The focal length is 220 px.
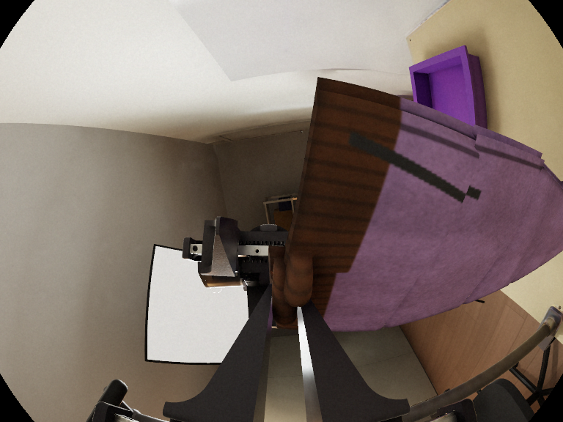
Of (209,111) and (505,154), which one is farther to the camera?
(209,111)

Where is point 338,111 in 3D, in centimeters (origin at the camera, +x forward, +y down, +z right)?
(7.1, -3.5, 2.0)

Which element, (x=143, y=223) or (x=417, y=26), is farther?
(x=143, y=223)

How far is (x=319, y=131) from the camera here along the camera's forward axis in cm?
7.5

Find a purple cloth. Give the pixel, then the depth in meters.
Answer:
(385, 215), 0.090 meters

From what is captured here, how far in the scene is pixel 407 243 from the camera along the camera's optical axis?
0.097 m

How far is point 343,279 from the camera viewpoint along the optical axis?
0.365 feet

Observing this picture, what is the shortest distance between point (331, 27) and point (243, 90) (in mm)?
698

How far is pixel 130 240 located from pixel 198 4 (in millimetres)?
1423

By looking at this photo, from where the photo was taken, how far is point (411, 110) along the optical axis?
0.071 meters

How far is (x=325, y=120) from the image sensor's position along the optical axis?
7.3 cm

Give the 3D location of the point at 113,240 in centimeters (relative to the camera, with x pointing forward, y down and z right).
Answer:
(111.1, 18.4, -103.8)

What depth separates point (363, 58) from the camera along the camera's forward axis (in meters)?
0.810

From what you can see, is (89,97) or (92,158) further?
(92,158)

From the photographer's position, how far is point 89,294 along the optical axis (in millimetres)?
823

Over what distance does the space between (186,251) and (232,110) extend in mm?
1571

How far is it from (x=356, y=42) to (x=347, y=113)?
0.889 m

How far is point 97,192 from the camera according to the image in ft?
3.306
